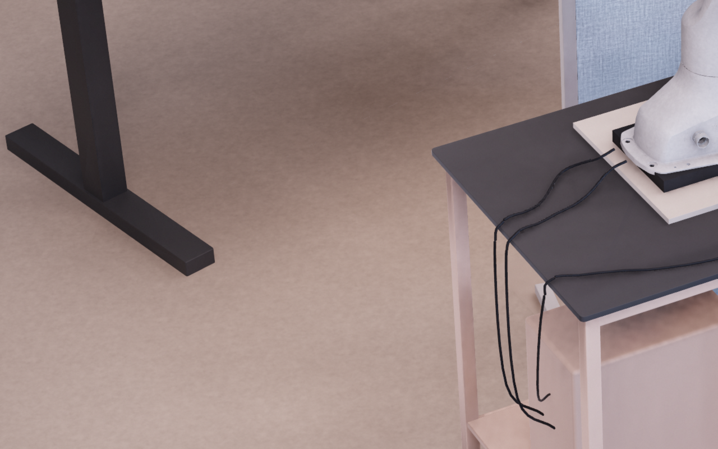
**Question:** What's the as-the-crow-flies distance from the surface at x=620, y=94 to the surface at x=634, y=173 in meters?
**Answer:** 0.25 metres

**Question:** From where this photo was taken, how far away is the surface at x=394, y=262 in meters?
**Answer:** 5.66 metres

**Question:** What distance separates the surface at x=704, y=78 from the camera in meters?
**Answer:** 4.49 metres

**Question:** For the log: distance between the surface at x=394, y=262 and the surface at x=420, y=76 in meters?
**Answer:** 0.70 metres

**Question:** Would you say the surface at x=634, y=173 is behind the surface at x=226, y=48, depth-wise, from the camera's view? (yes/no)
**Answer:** no

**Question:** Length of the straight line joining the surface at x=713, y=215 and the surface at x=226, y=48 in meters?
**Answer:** 2.12 metres

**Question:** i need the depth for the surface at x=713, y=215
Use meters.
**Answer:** 4.47 metres

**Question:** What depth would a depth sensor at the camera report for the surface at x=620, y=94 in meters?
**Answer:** 4.78 metres

